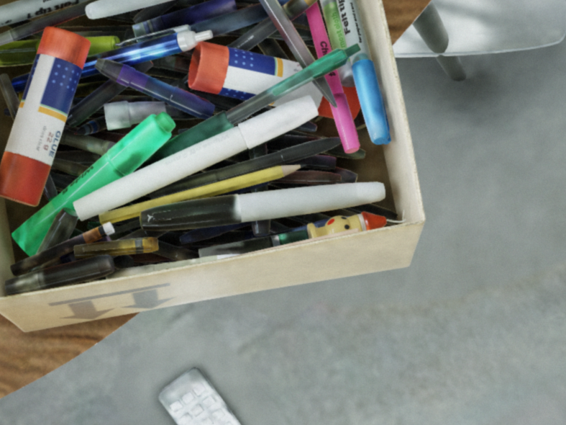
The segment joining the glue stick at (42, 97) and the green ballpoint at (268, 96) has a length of 0.12 m.
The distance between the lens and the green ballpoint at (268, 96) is 0.77 m.
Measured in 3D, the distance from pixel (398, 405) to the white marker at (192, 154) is 0.55 m.
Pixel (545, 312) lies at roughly 1.29 m from the camera.
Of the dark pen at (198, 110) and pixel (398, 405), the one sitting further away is pixel (398, 405).
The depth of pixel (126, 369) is 1.28 m.
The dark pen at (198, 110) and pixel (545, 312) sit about 0.59 m from each other.
